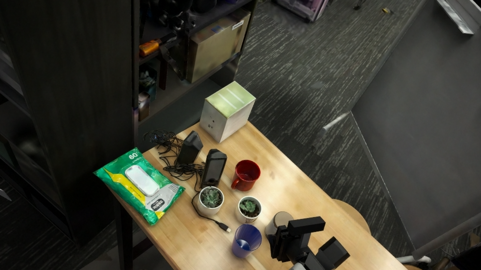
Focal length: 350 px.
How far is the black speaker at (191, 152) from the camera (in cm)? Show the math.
True span ~ 6.7 cm
Edge pixels: (180, 147), (198, 155)
Span in pixels = sqrt((198 - 180)**2 + (155 - 147)**2) = 20 px
Distance = focal length * true span / span in pixels = 350 * 6.7 / 20 = 117.2 cm
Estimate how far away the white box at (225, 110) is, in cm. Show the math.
True span ~ 22.2 cm
Edge pixels: (206, 132), (245, 89)
Span in pixels = sqrt((245 - 206)**2 + (132 - 89)**2) = 58 px
Distance = focal length * true span / span in pixels = 350 * 22.2 / 58 = 134.0 cm
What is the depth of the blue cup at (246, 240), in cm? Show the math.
True span ~ 10.8 cm
Edge pixels: (241, 258), (252, 225)
Span in pixels = sqrt((252 - 241)**2 + (258 - 225)**2) = 35 px
Distance = focal length * true span / span in pixels = 350 * 10.8 / 35 = 108.0 cm
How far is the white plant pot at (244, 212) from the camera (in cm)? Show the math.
True span ~ 9.3 cm
Edge pixels: (239, 221), (256, 198)
Span in pixels = sqrt((256 - 239)**2 + (221 - 198)**2) = 29 px
Distance = focal length * true span / span in pixels = 350 * 9.3 / 29 = 112.2 cm
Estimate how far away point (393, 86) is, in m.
2.308
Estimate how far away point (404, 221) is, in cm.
220.0
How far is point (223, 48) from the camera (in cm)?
192.0
